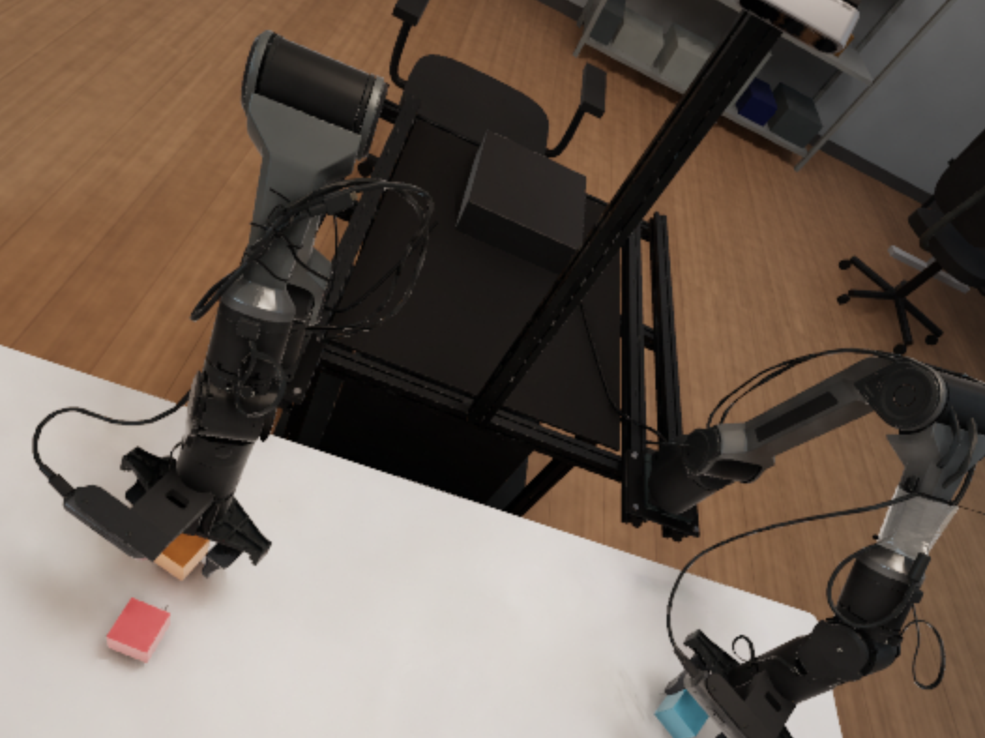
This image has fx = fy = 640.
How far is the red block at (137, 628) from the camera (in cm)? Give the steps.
Real span ≈ 4.4 cm
Opposite edges: (118, 617), (159, 641)
Apparent span = sqrt((159 - 118)^2 + (641 - 617)^2) = 48 px
Depth = focal length * real span / apparent span = 640 * 4.4 / 48 = 58.7 cm
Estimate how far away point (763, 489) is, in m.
2.256
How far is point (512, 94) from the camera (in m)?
2.155
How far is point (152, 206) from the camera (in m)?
1.924
